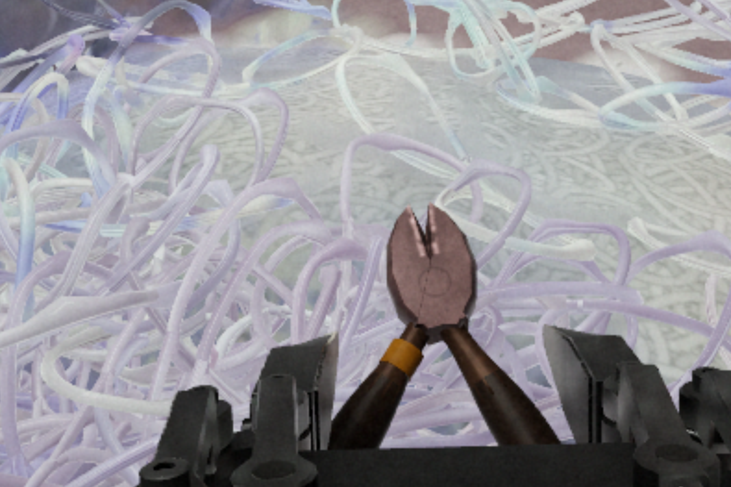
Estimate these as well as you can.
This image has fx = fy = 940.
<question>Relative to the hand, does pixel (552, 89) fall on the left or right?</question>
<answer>right</answer>
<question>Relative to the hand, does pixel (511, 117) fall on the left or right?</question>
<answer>right</answer>
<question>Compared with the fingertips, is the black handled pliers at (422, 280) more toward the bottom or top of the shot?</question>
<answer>Top</answer>
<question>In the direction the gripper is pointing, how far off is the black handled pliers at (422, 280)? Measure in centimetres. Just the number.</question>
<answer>0.9</answer>
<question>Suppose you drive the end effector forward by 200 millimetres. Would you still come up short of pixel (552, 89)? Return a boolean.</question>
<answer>True</answer>
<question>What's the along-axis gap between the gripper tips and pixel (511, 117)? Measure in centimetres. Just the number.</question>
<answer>23.1</answer>
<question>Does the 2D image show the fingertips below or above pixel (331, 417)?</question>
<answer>Above</answer>
